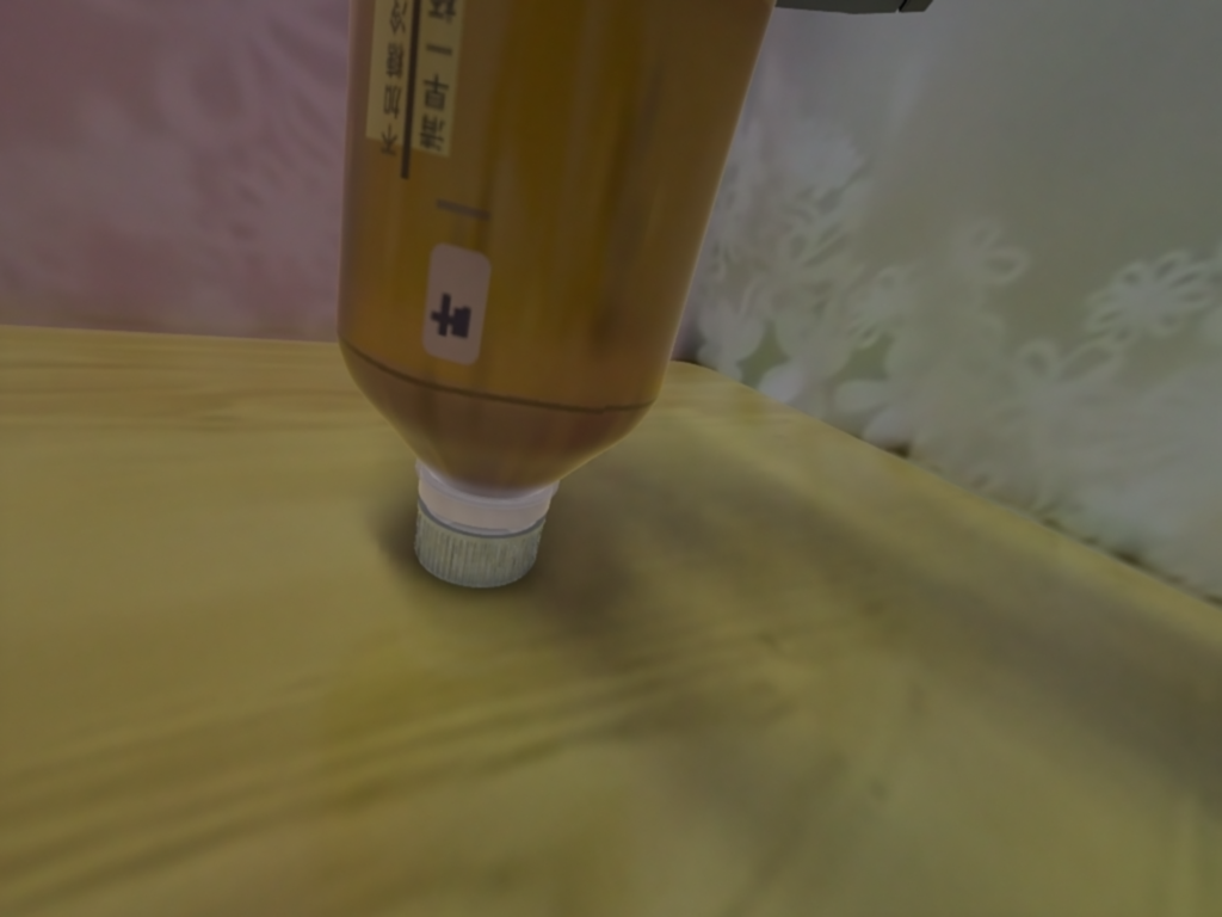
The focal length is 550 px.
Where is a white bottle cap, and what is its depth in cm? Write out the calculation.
Location: (481, 558)
Endpoints: (415, 536), (535, 554)
Apparent size = √((535 − 415)² + (554 − 536)²) = 121 px
Actual size ≈ 2.7 cm
Distance = focal length × actual size / apparent size = 550 × 2.7 / 121 = 12.3 cm
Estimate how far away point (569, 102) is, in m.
0.070
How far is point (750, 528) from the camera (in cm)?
18.2
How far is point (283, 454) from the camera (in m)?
0.155
